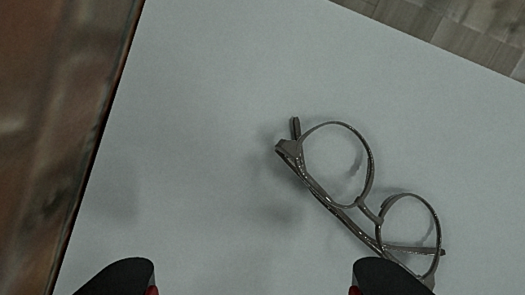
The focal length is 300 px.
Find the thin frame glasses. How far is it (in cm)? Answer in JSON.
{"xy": [348, 164], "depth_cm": 19.3}
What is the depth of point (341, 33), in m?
0.196
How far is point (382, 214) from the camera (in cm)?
19.2
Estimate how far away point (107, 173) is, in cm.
22.7
